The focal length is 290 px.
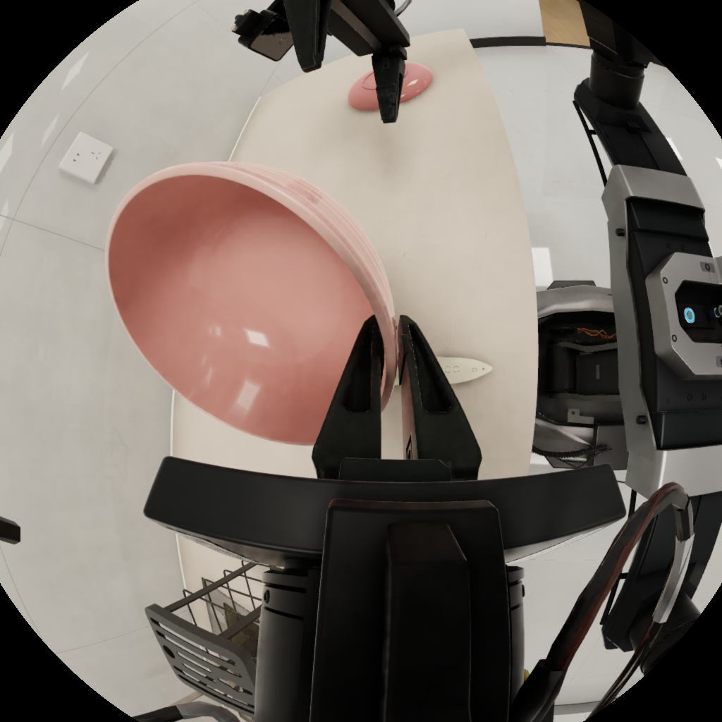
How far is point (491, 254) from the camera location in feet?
0.911

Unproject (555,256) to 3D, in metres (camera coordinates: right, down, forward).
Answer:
(0.762, -0.411, 0.919)

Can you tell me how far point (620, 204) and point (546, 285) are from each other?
2.695ft

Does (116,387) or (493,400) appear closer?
(493,400)

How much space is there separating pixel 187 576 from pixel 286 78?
1.498m

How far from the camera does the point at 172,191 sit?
0.292ft

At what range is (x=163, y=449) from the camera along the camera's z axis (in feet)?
1.559

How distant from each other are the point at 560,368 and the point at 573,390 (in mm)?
76

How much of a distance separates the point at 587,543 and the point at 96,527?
1455mm

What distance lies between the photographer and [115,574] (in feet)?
1.038

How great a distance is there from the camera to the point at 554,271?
3.012ft

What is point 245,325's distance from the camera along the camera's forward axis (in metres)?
0.185

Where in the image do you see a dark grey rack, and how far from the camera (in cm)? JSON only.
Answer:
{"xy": [156, 615], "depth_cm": 14.3}

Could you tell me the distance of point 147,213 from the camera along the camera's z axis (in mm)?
92

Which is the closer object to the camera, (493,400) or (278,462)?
(493,400)

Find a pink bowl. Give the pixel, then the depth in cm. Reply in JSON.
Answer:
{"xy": [287, 287], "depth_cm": 16.8}

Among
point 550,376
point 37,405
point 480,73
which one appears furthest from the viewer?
point 550,376

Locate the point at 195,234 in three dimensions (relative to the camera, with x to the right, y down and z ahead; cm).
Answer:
(-9.2, -7.1, 13.5)

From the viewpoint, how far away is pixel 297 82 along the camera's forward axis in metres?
0.514
